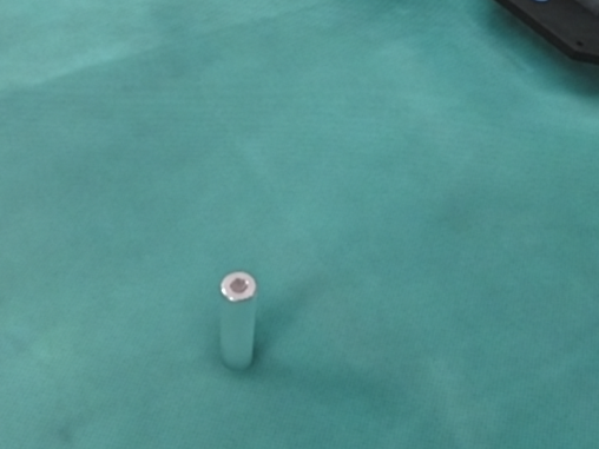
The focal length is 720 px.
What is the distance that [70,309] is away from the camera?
28.9cm

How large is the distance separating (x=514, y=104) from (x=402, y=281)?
0.142 meters

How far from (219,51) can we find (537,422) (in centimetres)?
25.0

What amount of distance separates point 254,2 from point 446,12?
4.68 inches

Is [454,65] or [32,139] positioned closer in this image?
[32,139]

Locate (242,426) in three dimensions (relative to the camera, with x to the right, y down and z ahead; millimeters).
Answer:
(-21, 73, 265)

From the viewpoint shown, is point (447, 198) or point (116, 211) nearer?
point (116, 211)

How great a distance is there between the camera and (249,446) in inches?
10.26

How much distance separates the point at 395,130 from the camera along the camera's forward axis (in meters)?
0.370

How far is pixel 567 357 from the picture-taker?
0.965 feet

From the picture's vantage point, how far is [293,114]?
1.216 feet

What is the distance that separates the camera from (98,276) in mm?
300

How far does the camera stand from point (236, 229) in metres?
0.321

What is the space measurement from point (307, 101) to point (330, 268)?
0.107m

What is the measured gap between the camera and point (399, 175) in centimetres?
35.0

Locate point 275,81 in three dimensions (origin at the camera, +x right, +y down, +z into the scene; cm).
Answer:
(-1.3, -7.7, 38.6)

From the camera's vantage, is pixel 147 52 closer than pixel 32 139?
No
